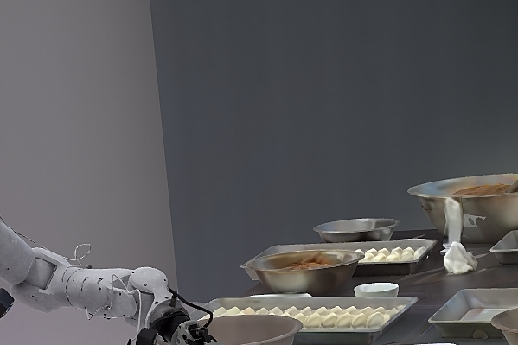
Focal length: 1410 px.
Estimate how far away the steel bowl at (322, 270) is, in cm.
348.9
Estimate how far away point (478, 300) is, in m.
3.144
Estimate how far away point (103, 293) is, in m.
2.698
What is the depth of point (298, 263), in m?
3.644
